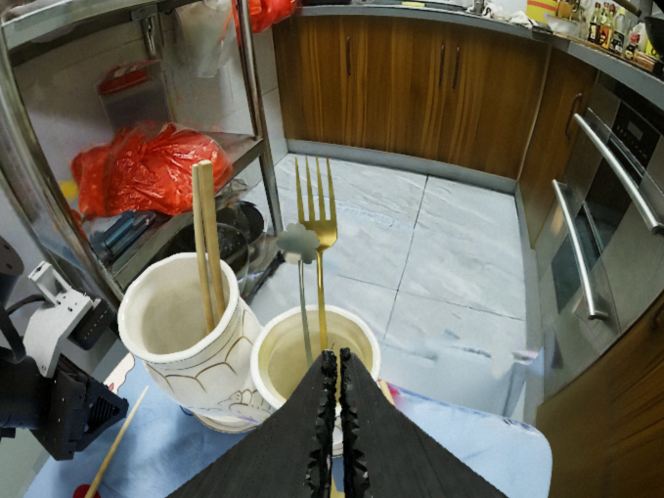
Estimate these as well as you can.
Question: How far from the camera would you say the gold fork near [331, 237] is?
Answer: 214 millimetres.

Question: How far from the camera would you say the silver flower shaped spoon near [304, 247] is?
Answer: 213 millimetres.

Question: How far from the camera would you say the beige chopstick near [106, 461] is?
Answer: 212 millimetres.

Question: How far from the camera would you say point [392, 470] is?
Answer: 37 millimetres.

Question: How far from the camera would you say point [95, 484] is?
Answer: 190 millimetres.

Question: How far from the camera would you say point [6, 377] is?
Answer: 112 millimetres.

